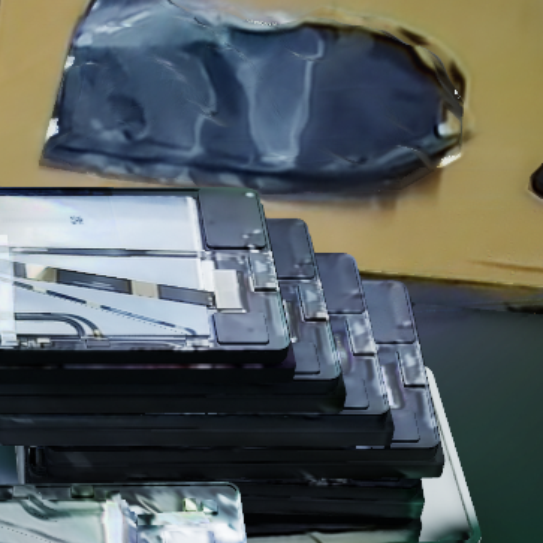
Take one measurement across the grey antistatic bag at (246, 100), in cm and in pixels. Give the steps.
True span ~ 31.1 cm
Edges: (61, 81), (462, 123)
Span in pixels = sqrt((462 - 61)**2 + (123 - 81)**2) = 403 px
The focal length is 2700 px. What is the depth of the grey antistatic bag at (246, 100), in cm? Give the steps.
Distance from the camera = focal length * true span / span in pixels = 2700 * 31.1 / 403 = 208.4 cm
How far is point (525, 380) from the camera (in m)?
1.948
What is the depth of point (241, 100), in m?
2.099
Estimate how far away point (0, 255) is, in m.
1.631
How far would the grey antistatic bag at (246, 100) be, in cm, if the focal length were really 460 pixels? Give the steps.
Distance from the camera = focal length * true span / span in pixels = 460 * 31.1 / 403 = 35.5 cm
